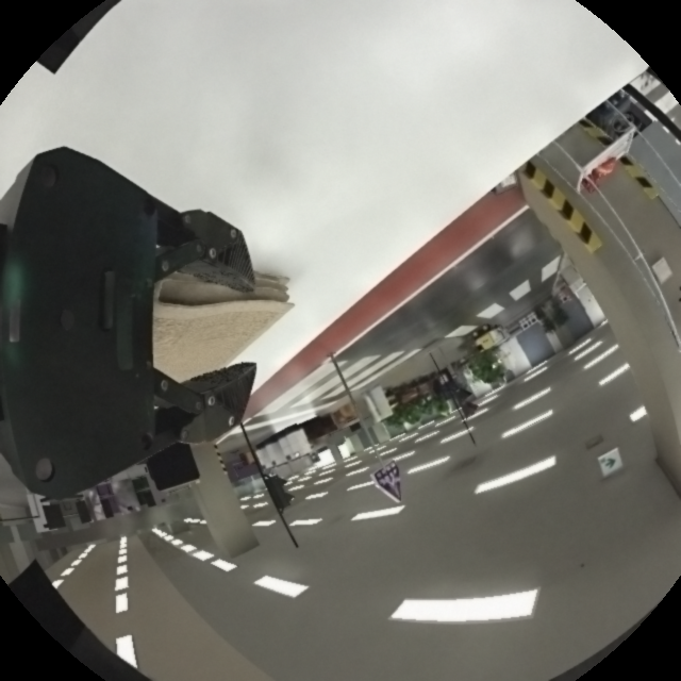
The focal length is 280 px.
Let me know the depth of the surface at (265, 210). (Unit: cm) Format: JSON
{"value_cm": 22.0}
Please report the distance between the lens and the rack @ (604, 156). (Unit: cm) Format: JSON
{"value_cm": 83.5}
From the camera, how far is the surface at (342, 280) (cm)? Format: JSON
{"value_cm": 38.6}
